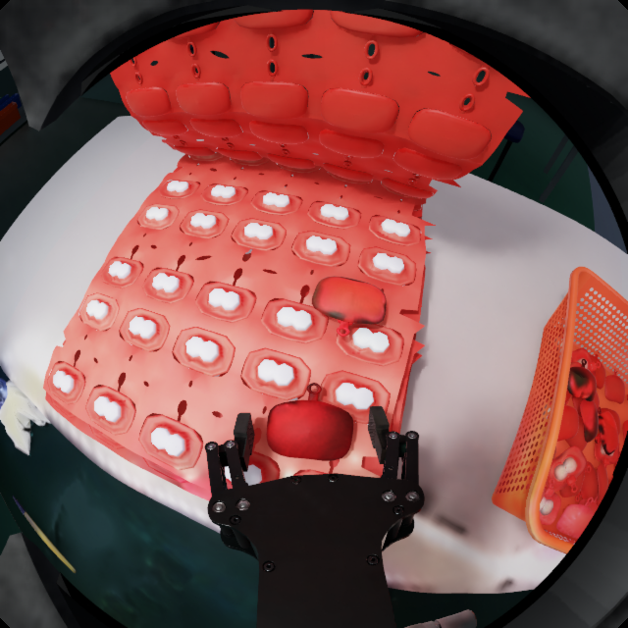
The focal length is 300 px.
viewer distance to the white crumpled tissue at x=14, y=410 (centimetres)	22.8
camera proximity the spot at pixel x=449, y=75 vs the orange basket at x=532, y=496	spot at pixel x=449, y=75
the spot at pixel x=346, y=161 depth from viewpoint (centimetres)	23.6
